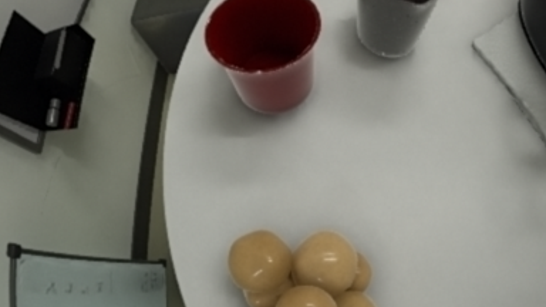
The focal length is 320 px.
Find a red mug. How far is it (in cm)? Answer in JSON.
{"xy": [250, 37], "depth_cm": 29.7}
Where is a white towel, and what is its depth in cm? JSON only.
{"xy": [508, 43], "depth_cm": 26.2}
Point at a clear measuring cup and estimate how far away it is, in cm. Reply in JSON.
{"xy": [380, 31], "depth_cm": 26.1}
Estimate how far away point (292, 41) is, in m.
0.30
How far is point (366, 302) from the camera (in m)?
0.19
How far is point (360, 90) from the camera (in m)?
0.29
